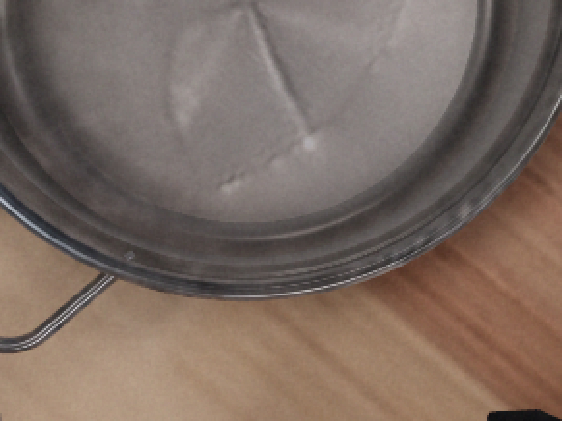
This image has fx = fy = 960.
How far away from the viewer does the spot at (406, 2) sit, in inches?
6.2 in
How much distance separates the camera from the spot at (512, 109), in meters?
0.138 m
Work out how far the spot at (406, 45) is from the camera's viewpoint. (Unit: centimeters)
15.8 cm
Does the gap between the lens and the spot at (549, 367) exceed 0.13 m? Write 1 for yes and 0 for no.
1
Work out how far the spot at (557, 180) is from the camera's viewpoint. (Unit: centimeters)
16.0 cm
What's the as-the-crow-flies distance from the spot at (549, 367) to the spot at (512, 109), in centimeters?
4.6 cm
